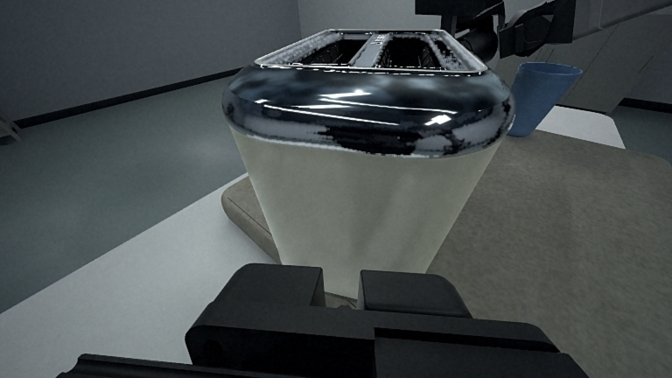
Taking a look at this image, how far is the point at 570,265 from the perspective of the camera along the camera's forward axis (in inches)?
8.23

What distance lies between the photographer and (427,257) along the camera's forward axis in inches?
5.43

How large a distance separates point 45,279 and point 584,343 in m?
1.87

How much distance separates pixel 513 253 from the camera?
8.67 inches

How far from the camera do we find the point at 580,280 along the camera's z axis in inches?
7.79

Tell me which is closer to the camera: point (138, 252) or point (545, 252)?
point (545, 252)

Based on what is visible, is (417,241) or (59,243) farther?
(59,243)

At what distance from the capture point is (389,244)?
117 mm

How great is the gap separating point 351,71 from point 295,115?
4.3 cm

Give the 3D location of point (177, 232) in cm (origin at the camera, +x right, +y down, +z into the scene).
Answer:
(-23.1, 6.3, 30.5)

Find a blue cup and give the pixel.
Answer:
(532,98)

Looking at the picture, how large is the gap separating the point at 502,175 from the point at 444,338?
14.53 inches

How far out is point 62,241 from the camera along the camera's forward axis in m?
1.20

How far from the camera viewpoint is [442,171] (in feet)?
0.27

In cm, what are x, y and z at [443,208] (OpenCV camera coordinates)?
(5.1, 0.9, 10.0)

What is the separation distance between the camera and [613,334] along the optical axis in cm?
16.6

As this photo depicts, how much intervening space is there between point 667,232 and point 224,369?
44.0 centimetres

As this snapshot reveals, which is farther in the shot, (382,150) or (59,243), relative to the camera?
(59,243)
